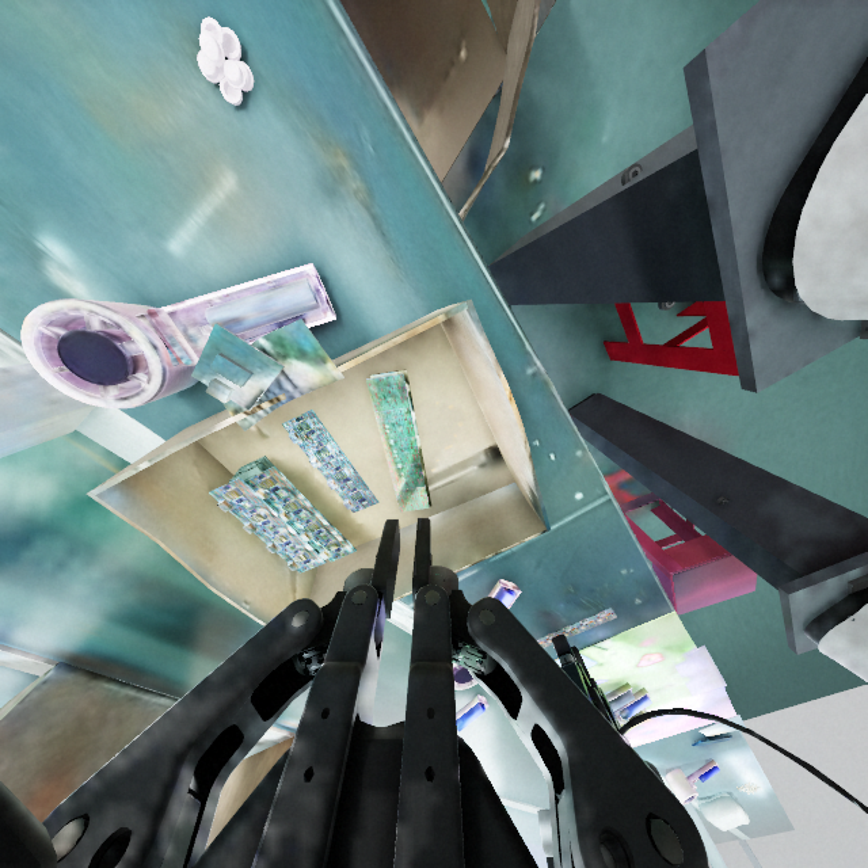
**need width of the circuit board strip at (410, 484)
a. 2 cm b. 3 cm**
b. 3 cm

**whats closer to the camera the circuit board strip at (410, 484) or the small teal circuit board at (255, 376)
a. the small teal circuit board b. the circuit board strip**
a. the small teal circuit board

